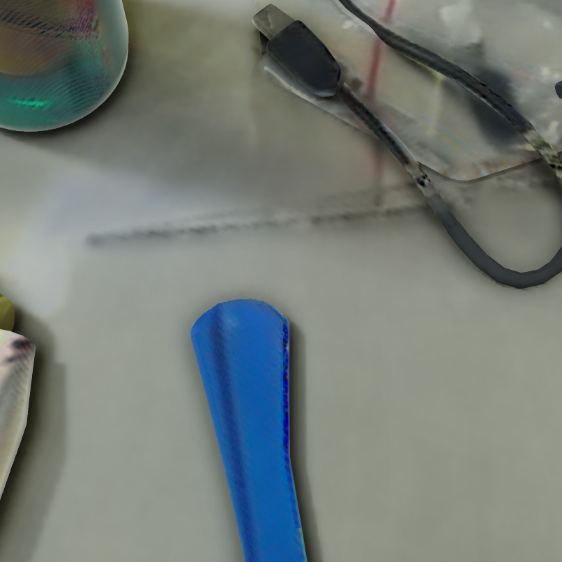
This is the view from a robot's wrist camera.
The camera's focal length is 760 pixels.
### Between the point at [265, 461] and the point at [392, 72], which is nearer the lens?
point at [265, 461]

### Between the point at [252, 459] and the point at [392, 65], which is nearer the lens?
point at [252, 459]

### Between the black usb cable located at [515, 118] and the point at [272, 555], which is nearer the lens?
point at [272, 555]

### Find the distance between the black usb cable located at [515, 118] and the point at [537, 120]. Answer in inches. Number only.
0.5

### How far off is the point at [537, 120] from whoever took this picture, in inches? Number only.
6.2

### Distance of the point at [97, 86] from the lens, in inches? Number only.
5.9

